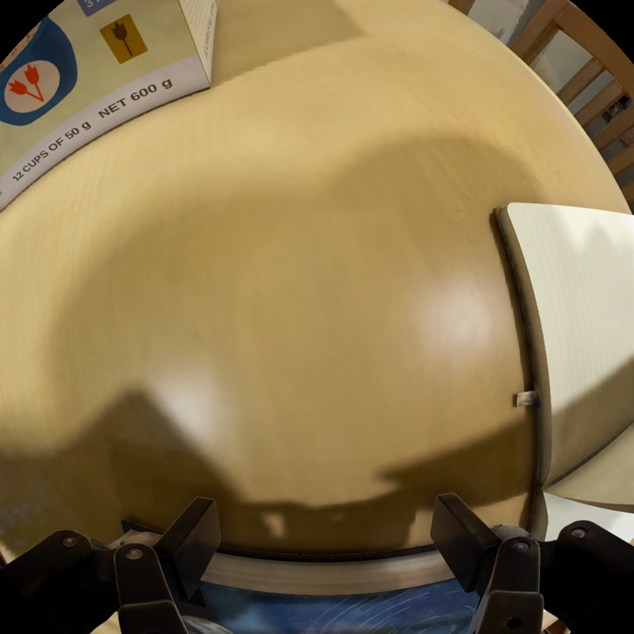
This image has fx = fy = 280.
### gripper-frame offset to pixel (142, 129)? Measure in m. Roughly is fine.
left 0.12; up 0.20; forward 0.01

### In gripper terms, how much left/right and up/down until the tool tip points at pixel (483, 69)? Measure in m. Roughly is fine.
right 0.13; up 0.29

### How far is pixel (38, 176) from the end effector fingertips? Measure in m. Roughly is fine. Just the number.
0.31

### How far is pixel (483, 69) from where the picture was taken? Measure in m. Roughly is fine. Just the number.
0.14

